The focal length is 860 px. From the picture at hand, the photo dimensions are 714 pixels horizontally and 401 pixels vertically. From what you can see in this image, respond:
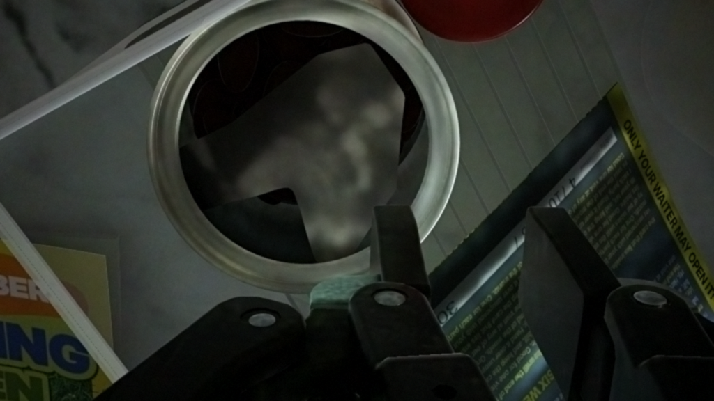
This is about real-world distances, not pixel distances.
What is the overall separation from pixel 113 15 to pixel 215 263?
0.315ft

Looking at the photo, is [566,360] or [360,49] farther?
[360,49]

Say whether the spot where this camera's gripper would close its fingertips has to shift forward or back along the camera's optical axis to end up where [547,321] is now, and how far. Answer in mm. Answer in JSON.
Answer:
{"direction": "back", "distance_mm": 18}

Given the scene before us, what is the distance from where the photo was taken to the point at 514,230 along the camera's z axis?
0.259 metres

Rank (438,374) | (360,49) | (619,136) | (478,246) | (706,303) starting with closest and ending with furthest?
(438,374) → (360,49) → (478,246) → (619,136) → (706,303)

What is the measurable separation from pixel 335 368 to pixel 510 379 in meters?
0.154

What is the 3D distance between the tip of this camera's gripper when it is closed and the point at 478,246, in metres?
0.081

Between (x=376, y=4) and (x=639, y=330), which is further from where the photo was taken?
(x=376, y=4)

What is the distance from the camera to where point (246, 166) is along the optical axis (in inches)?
9.63

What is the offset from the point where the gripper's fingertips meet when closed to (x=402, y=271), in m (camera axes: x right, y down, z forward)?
(-0.014, 0.001, -0.033)

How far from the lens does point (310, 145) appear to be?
243 millimetres

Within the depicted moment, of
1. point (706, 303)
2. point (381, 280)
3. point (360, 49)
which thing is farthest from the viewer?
point (706, 303)

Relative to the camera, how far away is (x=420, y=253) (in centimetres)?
14.5

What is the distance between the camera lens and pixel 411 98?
278 millimetres

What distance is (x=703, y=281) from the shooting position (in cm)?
31.0

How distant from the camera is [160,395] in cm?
9.9

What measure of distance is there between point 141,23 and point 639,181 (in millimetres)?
174

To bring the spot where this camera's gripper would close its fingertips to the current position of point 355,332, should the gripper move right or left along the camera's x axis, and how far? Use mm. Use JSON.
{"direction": "left", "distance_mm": 21}

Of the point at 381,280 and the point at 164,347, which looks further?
the point at 381,280

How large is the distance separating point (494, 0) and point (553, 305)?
108 mm

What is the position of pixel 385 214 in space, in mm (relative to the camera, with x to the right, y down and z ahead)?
(5, 3, 160)

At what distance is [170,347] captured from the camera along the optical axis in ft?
0.359

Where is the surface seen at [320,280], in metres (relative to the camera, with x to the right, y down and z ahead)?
(-0.011, 0.023, 0.248)

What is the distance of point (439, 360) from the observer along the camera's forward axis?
0.332 feet

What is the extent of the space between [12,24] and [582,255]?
0.212 m

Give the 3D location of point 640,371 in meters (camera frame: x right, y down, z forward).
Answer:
(0.036, 0.022, 0.108)
